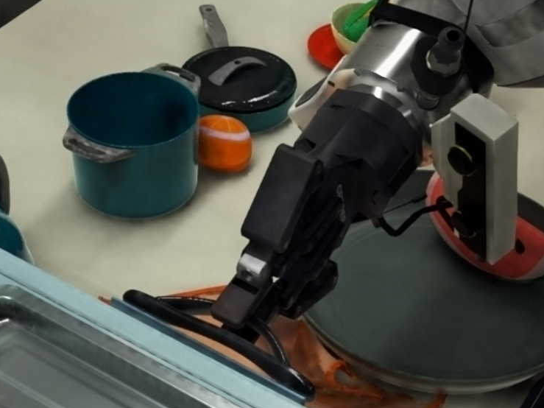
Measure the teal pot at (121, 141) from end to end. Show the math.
Actual span: about 13.6 cm
Edge pixels: (127, 218), (133, 71)
Apparent span = sqrt((133 - 127)^2 + (218 - 71)^2) = 147 px
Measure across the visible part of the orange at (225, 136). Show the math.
Actual span: about 5.0 cm
Edge pixels: (224, 171), (226, 116)
Apparent span = sqrt((226 - 224)^2 + (171 - 116)^2) = 55 px
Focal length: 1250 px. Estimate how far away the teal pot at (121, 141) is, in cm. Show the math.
Distance from the camera = focal length * actual span / apparent span = 1250 * 13.6 / 147 = 115.6 cm
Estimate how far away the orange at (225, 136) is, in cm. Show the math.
Distance from the camera = focal length * actual span / apparent span = 1250 * 5.0 / 55 = 113.6 cm
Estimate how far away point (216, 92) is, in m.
1.169
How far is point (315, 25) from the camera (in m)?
1.341
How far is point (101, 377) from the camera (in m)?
0.674
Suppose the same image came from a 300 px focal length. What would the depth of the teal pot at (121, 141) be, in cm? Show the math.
Distance from the camera = focal length * actual span / apparent span = 300 * 13.6 / 147 = 27.8 cm
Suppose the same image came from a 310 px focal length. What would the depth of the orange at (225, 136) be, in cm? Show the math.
Distance from the camera = focal length * actual span / apparent span = 310 * 5.0 / 55 = 28.2 cm
